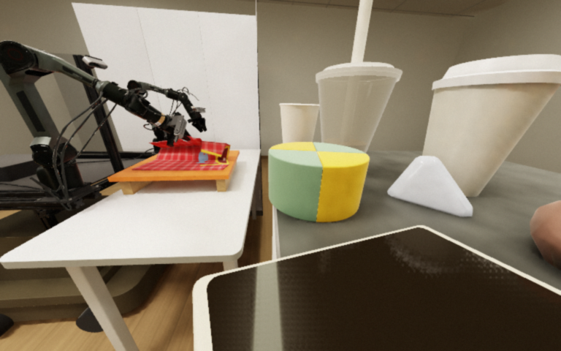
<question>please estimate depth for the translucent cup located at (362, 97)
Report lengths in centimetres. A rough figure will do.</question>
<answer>approx. 17 centimeters</answer>
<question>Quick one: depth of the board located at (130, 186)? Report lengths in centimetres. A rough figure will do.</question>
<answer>approx. 74 centimeters</answer>
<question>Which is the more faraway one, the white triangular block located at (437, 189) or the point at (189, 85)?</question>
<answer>the point at (189, 85)</answer>
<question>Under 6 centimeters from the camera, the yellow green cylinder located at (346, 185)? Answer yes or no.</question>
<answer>no</answer>
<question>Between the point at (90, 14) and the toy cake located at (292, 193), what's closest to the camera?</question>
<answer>the toy cake located at (292, 193)</answer>
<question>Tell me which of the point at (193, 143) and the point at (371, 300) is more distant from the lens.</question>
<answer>the point at (193, 143)</answer>
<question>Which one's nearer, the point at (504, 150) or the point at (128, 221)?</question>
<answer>the point at (504, 150)</answer>
